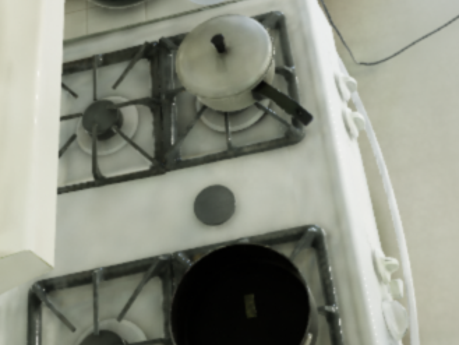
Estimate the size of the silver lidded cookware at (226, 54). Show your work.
Actual span: about 16.0 cm
Edge pixels: (189, 92), (258, 22)
Span in the image = sqrt((258 - 189)^2 + (92 - 22)^2) = 98 px
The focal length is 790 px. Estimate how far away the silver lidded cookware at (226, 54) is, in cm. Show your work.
Distance from the camera = focal length * actual span / span in the image = 790 * 16.0 / 98 = 129.0 cm
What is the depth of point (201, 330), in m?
1.097
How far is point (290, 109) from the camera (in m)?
1.189
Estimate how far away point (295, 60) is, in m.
1.338
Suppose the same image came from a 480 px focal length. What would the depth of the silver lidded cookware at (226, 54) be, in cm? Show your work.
Distance from the camera = focal length * actual span / span in the image = 480 * 16.0 / 98 = 78.4 cm
